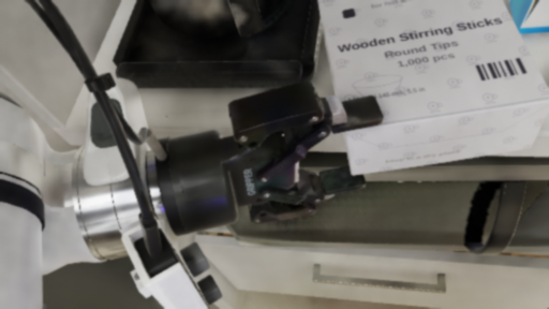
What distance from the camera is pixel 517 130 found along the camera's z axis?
1.093 feet

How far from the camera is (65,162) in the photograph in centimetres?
30.6

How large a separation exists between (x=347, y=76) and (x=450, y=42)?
84mm

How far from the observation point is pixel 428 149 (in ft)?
1.136

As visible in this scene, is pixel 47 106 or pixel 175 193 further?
pixel 47 106

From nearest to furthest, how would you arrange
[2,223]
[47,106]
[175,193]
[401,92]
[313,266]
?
[2,223] → [175,193] → [401,92] → [47,106] → [313,266]

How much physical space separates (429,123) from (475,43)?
8.0cm

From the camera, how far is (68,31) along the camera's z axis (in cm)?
18.3

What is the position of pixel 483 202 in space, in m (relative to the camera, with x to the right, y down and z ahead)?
(0.252, 0.058, 0.537)

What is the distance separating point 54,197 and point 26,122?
0.056 metres

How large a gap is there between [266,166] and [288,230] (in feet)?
1.240

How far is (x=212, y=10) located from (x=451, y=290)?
2.391ft

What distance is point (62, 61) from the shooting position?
0.457 meters

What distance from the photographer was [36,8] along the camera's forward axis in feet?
0.693

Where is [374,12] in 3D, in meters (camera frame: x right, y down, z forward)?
(0.085, -0.120, 0.375)

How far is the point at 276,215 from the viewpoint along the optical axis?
38.9 centimetres

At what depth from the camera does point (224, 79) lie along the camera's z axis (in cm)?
43.6

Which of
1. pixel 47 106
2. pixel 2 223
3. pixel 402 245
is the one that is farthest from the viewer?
pixel 402 245

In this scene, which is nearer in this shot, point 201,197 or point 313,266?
point 201,197

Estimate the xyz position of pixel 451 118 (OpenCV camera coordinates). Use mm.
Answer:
(126, -25, 314)

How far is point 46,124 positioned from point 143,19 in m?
0.155

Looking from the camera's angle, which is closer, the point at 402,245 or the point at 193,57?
the point at 193,57

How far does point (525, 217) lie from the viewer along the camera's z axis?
0.567 metres
